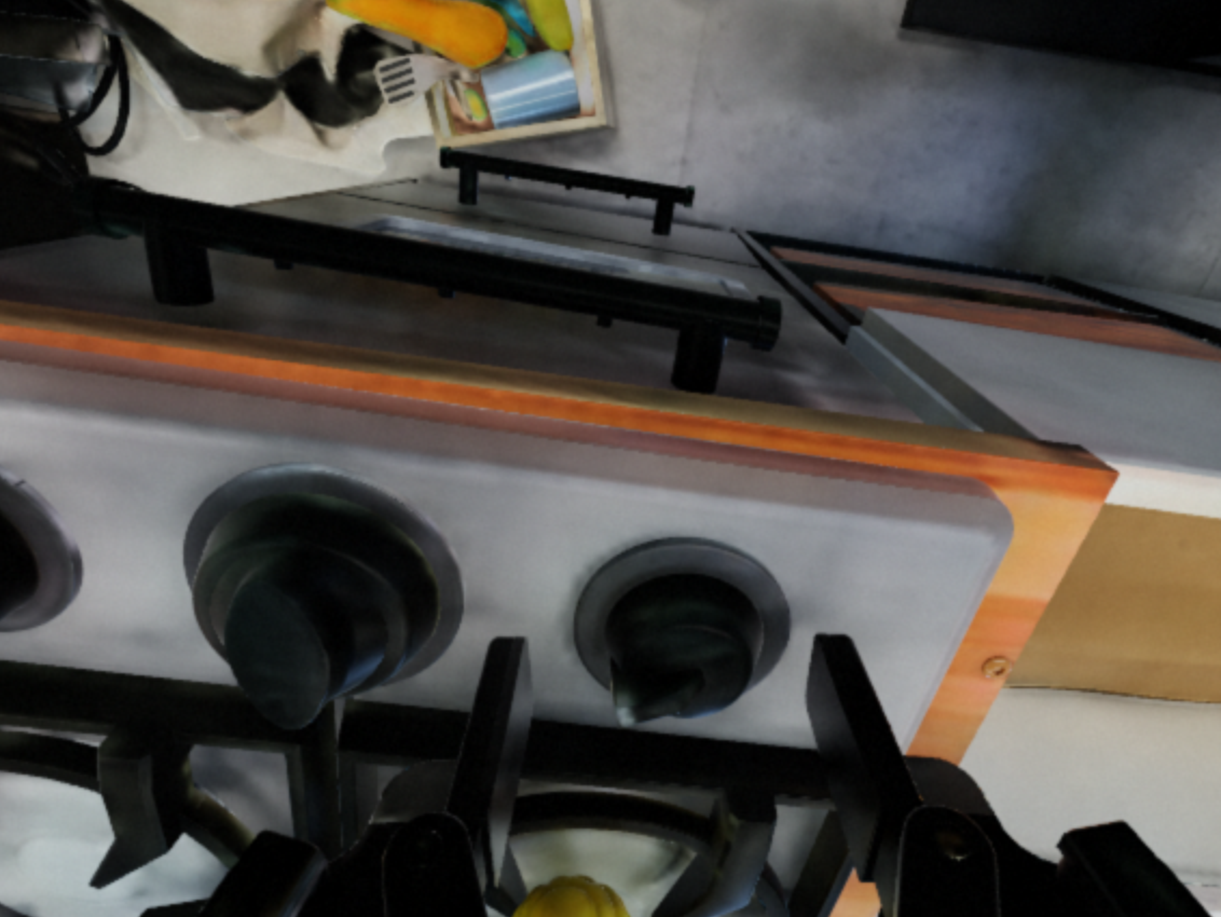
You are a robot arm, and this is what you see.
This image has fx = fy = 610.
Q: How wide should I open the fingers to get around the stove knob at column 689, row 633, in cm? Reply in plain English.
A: My estimate is 3.4 cm.
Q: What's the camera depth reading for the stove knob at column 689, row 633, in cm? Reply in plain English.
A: Around 12.3 cm.
